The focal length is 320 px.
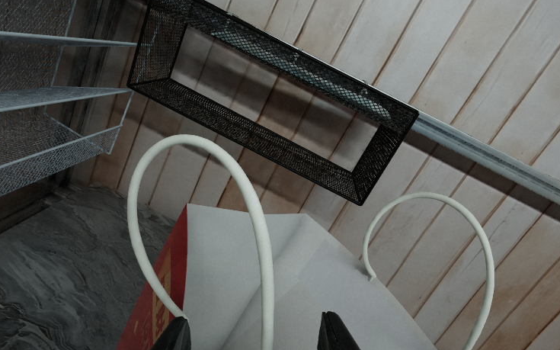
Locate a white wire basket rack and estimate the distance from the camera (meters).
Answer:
(7,100), 0.301 meters

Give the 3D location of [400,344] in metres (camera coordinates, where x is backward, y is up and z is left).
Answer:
(-0.224, -0.112, -0.080)

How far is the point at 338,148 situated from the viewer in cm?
53.7

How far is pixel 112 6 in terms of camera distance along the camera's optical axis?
0.461 m

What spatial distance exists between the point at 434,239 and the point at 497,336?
0.763ft

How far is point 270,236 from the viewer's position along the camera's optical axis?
10.40 inches

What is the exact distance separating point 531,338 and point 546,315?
55 mm

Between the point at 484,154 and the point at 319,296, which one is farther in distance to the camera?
the point at 484,154

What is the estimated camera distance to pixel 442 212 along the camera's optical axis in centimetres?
55.8

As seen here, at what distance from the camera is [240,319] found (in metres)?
0.324

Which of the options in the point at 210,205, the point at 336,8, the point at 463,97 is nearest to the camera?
the point at 336,8

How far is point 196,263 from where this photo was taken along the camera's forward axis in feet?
0.796

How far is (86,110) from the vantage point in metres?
0.540

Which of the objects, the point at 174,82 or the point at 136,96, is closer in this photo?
the point at 174,82

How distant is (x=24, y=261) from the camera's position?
0.410m

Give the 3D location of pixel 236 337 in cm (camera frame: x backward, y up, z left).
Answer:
(-32.7, -16.0, 4.4)

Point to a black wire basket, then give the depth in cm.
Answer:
(379, 133), 45.3 cm

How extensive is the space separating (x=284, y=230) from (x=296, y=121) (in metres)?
0.291

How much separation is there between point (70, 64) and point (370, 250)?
0.595 m
